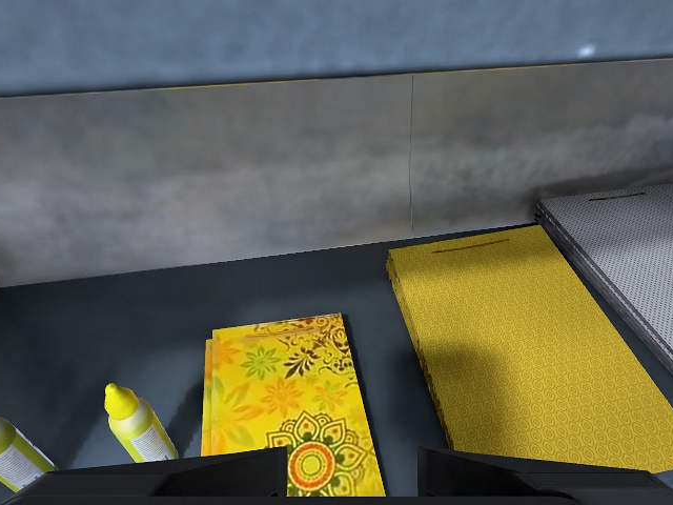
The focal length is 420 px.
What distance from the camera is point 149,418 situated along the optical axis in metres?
0.326

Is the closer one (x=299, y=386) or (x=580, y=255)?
(x=299, y=386)

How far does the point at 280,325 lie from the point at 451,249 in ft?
0.777

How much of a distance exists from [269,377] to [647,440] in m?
0.345

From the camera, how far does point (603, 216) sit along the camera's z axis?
596mm

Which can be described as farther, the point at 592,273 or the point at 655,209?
the point at 655,209

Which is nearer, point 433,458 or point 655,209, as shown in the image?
point 433,458

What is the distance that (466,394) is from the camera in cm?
39.3

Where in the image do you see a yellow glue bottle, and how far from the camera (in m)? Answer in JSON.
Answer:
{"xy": [146, 429], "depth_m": 0.325}

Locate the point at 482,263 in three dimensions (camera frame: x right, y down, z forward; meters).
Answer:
(0.182, 0.014, 0.510)

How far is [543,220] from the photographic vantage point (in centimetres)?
62.7

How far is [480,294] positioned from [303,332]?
208 mm

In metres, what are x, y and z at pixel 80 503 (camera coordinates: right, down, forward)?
(-0.029, 0.028, 0.048)

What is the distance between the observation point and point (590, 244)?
1.810ft

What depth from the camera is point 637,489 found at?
48 mm

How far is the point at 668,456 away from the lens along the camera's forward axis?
1.117ft

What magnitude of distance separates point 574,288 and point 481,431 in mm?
216

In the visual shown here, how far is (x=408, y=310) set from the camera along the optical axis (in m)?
0.478
